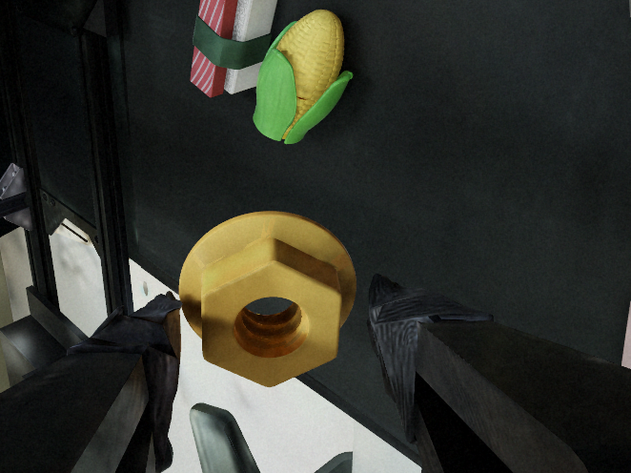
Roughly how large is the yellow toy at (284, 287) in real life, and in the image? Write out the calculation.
Real span ~ 3.4 cm
Endpoints: (192, 329), (350, 257)
Apparent span = sqrt((350 - 192)**2 + (329 - 257)**2) = 174 px
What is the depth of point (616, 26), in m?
0.308
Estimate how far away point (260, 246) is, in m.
0.136
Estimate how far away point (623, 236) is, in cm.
33.2
